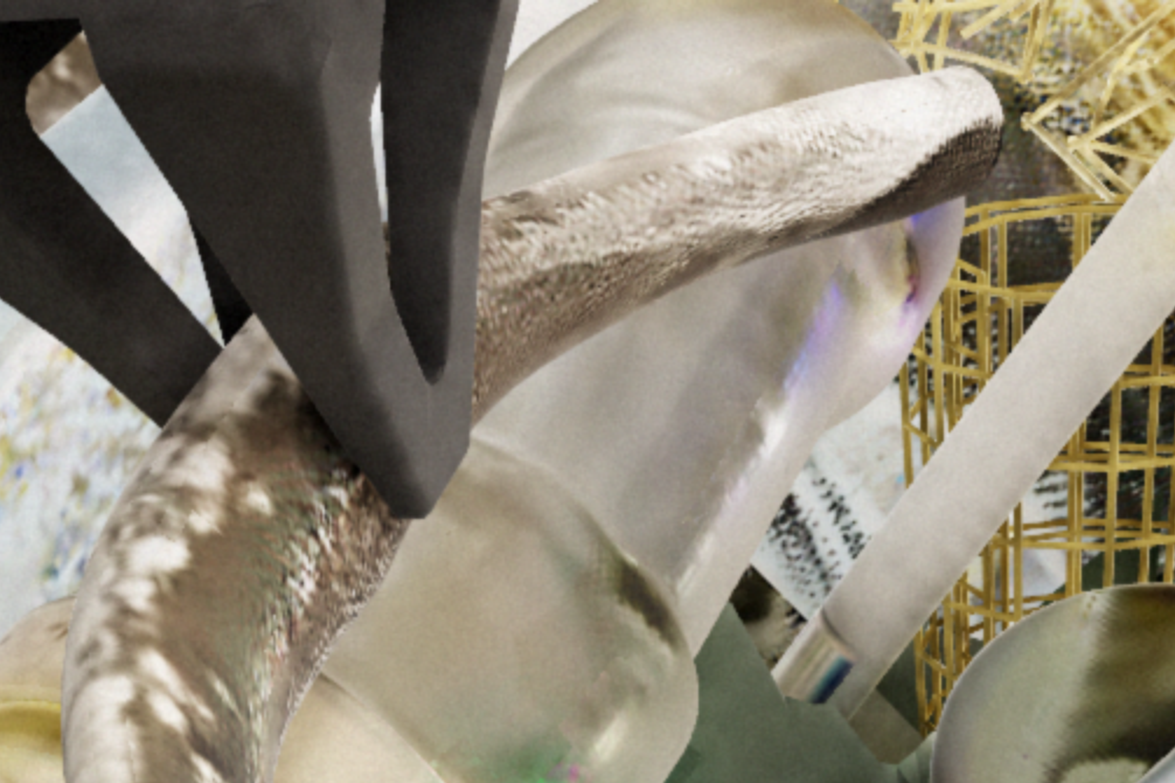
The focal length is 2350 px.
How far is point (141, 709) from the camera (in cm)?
19.9
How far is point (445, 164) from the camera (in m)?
0.25
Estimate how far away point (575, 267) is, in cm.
28.7
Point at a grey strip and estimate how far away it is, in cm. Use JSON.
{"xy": [1101, 333], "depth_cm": 39.4}
